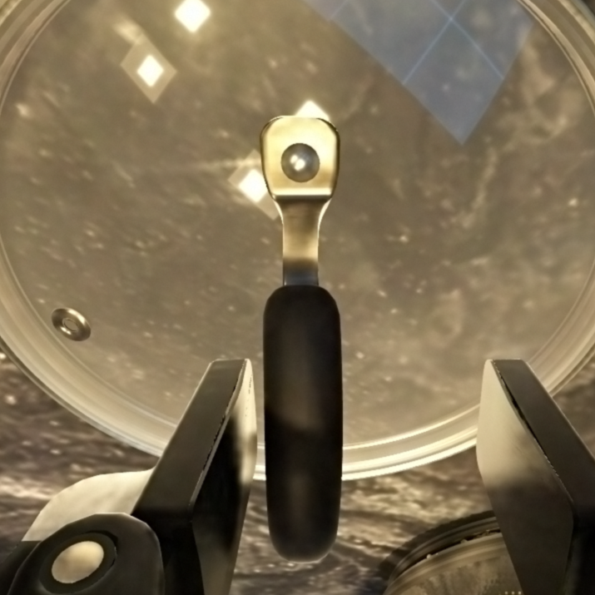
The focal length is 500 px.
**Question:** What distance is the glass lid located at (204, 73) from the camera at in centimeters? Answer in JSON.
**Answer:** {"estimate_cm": 8.8}

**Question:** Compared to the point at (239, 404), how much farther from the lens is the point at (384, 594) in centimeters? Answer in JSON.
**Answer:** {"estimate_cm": 16.1}

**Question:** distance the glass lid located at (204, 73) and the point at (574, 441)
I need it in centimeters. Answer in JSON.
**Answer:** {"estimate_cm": 8.1}

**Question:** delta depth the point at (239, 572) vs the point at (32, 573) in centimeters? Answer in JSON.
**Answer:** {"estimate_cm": 21.0}

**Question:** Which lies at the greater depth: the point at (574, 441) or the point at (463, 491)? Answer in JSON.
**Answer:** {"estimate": "point at (463, 491)"}

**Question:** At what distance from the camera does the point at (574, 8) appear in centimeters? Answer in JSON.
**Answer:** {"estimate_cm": 8.4}

